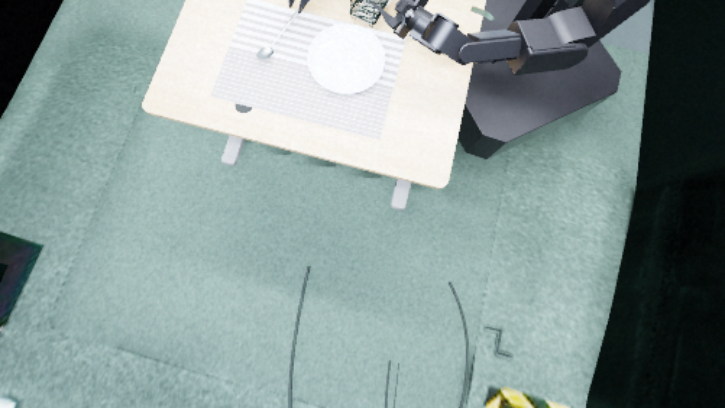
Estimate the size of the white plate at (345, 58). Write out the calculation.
True span ≈ 20.1 cm
Opposite edges: (308, 58), (384, 58)
Apparent span = 384 − 308 = 76 px
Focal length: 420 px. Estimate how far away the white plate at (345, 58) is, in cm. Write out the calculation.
Distance = focal length × true span / apparent span = 420 × 20.1 / 76 = 111.1 cm
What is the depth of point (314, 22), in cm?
113.1
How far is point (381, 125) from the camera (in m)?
1.061
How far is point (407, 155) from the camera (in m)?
1.045
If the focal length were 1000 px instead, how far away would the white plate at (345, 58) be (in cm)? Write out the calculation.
Distance = focal length × true span / apparent span = 1000 × 20.1 / 76 = 264.5 cm
